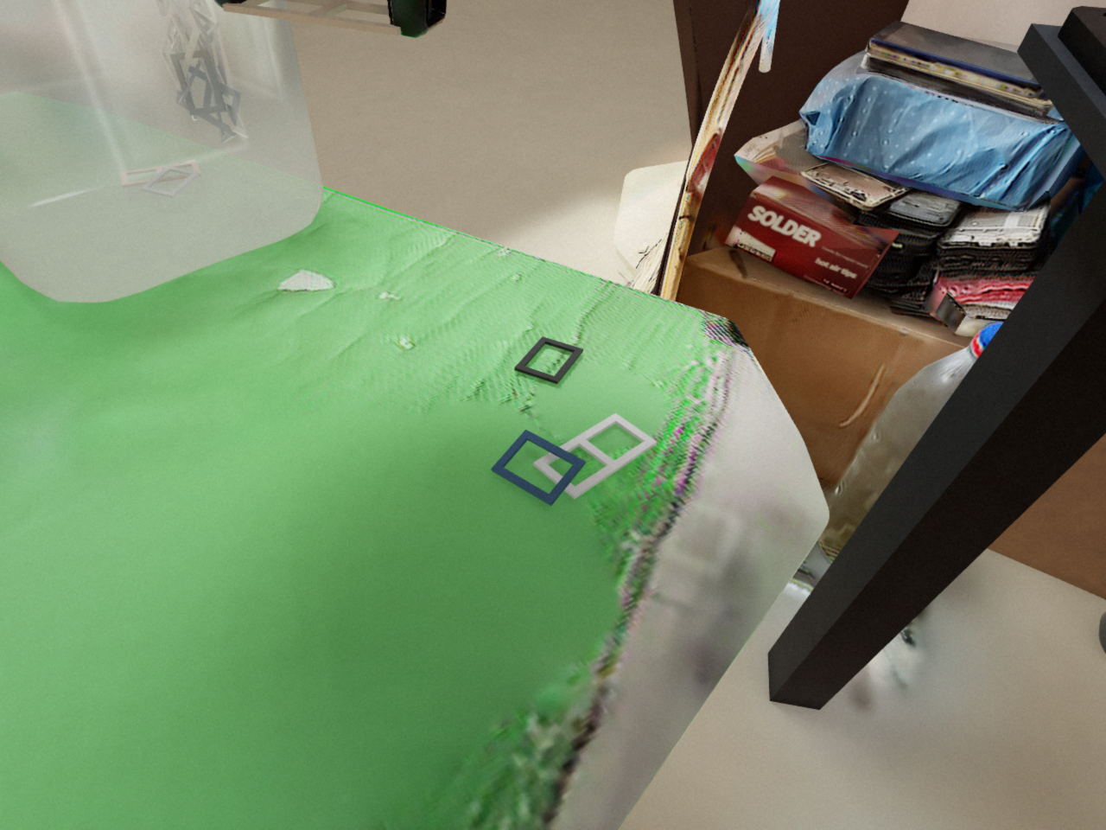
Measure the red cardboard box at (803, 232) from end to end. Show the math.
Actual size ≈ 13.2 cm
Edge pixels: (744, 206), (877, 265)
Size in pixels = √((877 − 744)² + (265 − 206)²) = 145 px
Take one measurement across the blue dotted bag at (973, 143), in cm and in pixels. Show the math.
Actual size ≈ 24.3 cm
Edge pixels: (811, 95), (1073, 173)
Size in pixels = √((1073 − 811)² + (173 − 95)²) = 273 px
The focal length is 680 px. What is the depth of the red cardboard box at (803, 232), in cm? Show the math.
Depth = focal length × actual size / size in pixels = 680 × 13.2 / 145 = 61.9 cm
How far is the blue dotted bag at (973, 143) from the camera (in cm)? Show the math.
Depth = focal length × actual size / size in pixels = 680 × 24.3 / 273 = 60.5 cm
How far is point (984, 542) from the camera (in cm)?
38.6
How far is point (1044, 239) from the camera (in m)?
0.550
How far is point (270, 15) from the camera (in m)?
0.112
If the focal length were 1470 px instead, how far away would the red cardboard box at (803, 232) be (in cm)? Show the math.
Depth = focal length × actual size / size in pixels = 1470 × 13.2 / 145 = 133.8 cm
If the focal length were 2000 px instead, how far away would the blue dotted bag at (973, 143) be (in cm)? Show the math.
Depth = focal length × actual size / size in pixels = 2000 × 24.3 / 273 = 178.0 cm
